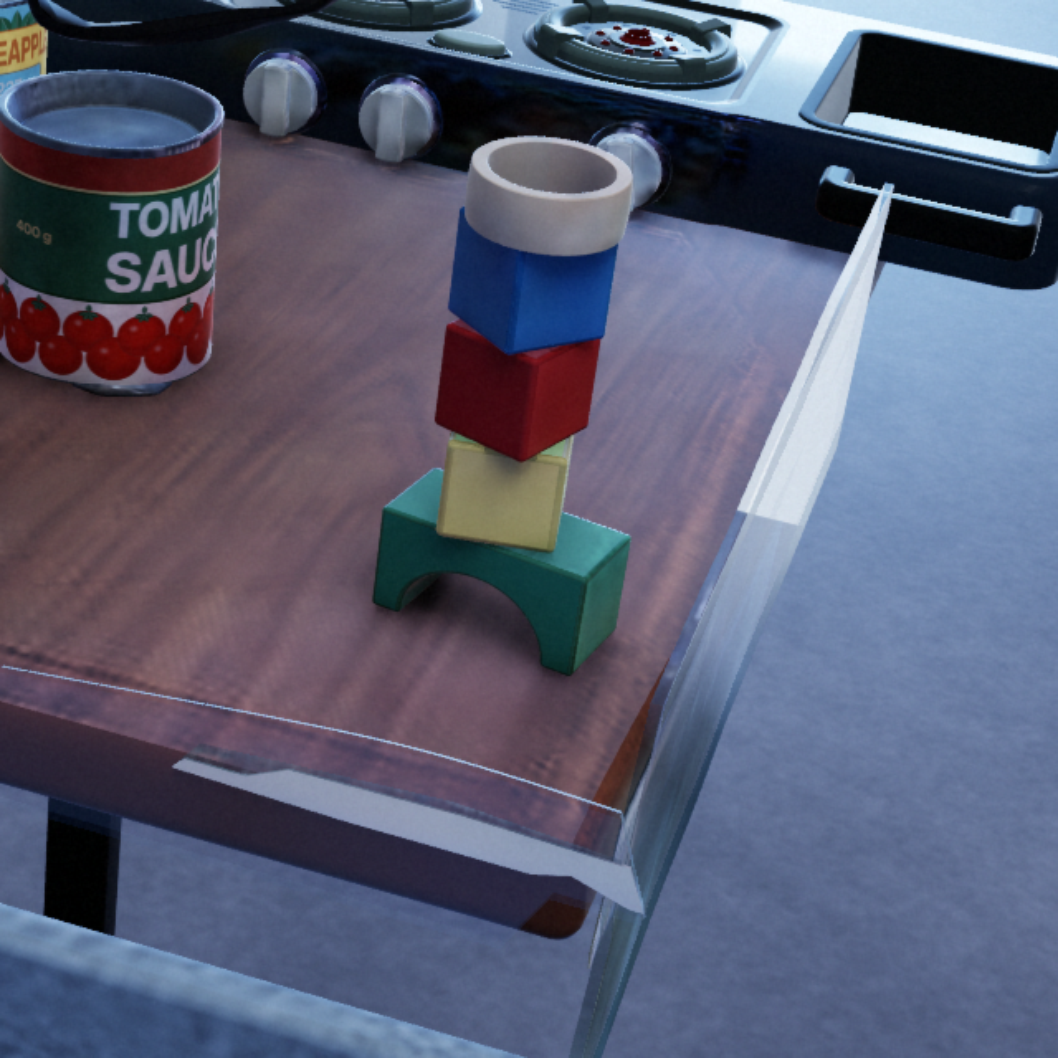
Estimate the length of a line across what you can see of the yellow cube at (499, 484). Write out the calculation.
Actual size ≈ 3.2 cm
Endpoints: (443, 476), (565, 495)
Size in pixels = √((565 - 443)² + (495 - 476)²) = 123 px
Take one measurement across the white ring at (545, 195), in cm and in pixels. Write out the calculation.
Actual size ≈ 4.0 cm
Endpoints: (466, 187), (629, 205)
Size in pixels = √((629 - 466)² + (205 - 187)²) = 164 px
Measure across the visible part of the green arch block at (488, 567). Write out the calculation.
Actual size ≈ 6.8 cm
Endpoints: (380, 529), (617, 612)
Size in pixels = √((617 - 380)² + (612 - 529)²) = 251 px
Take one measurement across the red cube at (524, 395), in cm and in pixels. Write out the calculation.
Actual size ≈ 4.1 cm
Endpoints: (439, 383), (591, 405)
Size in pixels = √((591 - 439)² + (405 - 383)²) = 154 px
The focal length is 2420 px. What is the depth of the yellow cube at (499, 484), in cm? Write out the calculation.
Distance = focal length · actual size / size in pixels = 2420 · 3.2 / 123 = 63.0 cm
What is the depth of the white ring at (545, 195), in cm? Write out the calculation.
Distance = focal length · actual size / size in pixels = 2420 · 4.0 / 164 = 59.0 cm
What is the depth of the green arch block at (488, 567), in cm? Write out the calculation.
Distance = focal length · actual size / size in pixels = 2420 · 6.8 / 251 = 65.6 cm
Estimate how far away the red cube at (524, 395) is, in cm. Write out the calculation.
Distance = focal length · actual size / size in pixels = 2420 · 4.1 / 154 = 64.4 cm
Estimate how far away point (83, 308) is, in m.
0.74
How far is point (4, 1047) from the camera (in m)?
0.37
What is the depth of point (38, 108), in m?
0.76
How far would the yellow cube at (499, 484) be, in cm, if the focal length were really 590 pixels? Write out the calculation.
Distance = focal length · actual size / size in pixels = 590 · 3.2 / 123 = 15.3 cm
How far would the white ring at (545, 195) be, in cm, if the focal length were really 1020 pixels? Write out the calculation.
Distance = focal length · actual size / size in pixels = 1020 · 4.0 / 164 = 24.9 cm
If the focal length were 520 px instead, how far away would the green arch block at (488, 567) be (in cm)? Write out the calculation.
Distance = focal length · actual size / size in pixels = 520 · 6.8 / 251 = 14.1 cm
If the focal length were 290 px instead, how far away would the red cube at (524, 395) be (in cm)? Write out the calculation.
Distance = focal length · actual size / size in pixels = 290 · 4.1 / 154 = 7.7 cm
